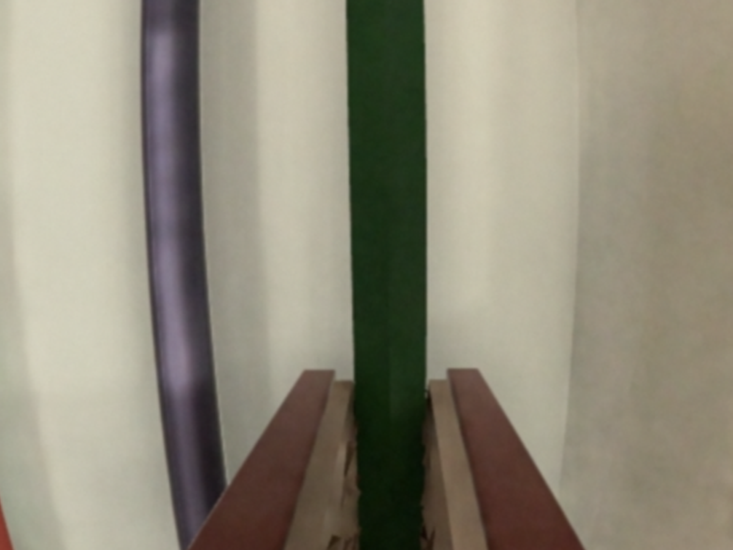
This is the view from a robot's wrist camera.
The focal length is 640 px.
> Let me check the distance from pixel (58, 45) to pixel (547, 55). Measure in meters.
My estimate is 0.062 m.
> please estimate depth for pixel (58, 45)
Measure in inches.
Its depth is about 3.0 in.
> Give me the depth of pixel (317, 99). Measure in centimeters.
Close to 7.5 cm.
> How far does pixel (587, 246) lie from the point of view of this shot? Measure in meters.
Roughly 0.076 m from the viewpoint.
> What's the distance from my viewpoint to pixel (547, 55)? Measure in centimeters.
Maybe 7.4 cm.
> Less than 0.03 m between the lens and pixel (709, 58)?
no
